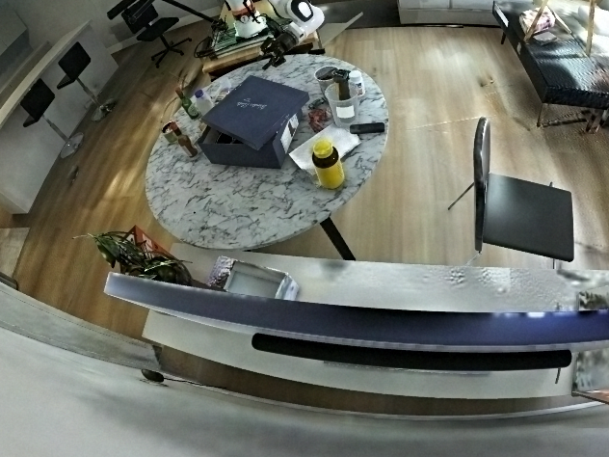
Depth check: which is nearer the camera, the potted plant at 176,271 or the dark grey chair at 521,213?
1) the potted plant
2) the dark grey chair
1)
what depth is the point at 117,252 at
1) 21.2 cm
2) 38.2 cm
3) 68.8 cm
3)
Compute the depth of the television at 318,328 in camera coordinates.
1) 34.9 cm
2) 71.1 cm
1)
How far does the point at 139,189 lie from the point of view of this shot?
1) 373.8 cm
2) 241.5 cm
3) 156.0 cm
2)
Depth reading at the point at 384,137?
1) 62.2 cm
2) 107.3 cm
2)
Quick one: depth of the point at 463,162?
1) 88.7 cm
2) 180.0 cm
2)
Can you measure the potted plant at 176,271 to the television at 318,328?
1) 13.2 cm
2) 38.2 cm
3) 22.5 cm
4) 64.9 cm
4)
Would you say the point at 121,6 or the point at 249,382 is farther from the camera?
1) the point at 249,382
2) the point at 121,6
1)
